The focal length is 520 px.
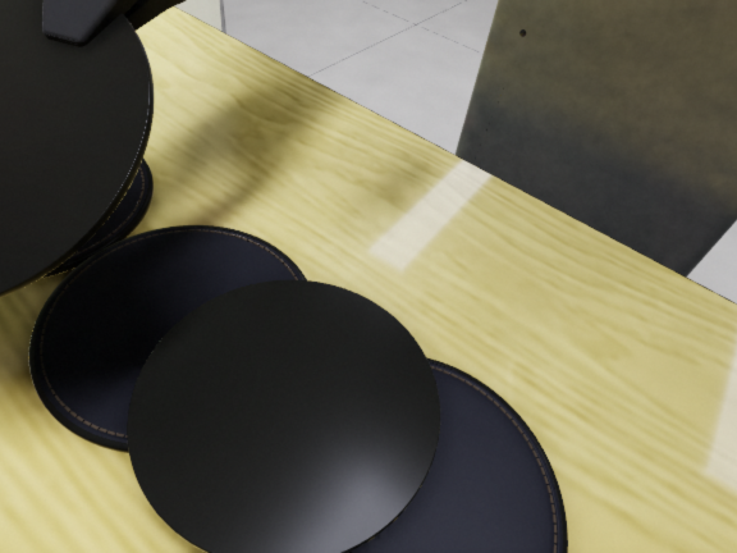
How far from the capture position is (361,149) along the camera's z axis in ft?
1.032

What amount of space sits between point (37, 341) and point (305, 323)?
105 millimetres

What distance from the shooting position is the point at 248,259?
242 mm

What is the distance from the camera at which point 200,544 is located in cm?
15.7

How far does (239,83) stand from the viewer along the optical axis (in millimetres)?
349

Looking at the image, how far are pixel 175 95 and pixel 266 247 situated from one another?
0.501ft

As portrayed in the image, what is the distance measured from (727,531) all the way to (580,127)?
0.764 ft

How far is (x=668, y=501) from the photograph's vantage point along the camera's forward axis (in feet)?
0.627

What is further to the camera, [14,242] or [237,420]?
[237,420]

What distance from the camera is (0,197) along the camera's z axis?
143 millimetres

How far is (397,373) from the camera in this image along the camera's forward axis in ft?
0.668

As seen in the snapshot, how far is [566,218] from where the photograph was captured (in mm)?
292

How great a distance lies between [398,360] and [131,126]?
126mm

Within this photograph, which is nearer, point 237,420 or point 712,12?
point 237,420

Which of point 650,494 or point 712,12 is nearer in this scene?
point 650,494

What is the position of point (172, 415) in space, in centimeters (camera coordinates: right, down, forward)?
(-7.0, 4.9, 18.3)

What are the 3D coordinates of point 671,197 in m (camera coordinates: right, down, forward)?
(0.185, -0.048, 0.317)
